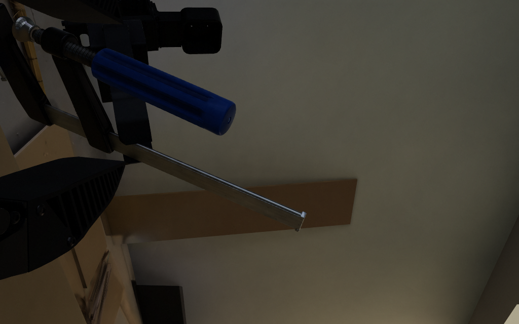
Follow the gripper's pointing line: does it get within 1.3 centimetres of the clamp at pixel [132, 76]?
nope
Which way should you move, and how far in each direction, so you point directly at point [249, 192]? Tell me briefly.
Shift 4.2 centimetres right and 7.7 centimetres down.
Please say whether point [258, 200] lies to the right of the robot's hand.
yep
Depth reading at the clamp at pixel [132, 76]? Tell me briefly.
The clamp at pixel [132, 76] sits about 25.2 centimetres away.
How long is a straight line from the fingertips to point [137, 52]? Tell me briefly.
roughly 24.0 centimetres
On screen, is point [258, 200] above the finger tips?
Nope.
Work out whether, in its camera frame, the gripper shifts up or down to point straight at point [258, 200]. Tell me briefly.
Shift down, then it points at point [258, 200].
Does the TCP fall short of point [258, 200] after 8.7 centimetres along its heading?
yep
